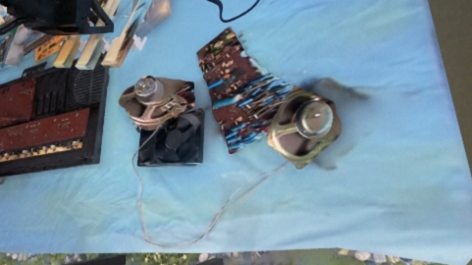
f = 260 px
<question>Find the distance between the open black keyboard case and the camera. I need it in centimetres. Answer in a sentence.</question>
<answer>The distance from the camera to the open black keyboard case comes out to 50.2 cm.</answer>
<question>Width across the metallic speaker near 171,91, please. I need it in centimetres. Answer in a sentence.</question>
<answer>Measured across, the metallic speaker near 171,91 comes to 11.4 cm.</answer>
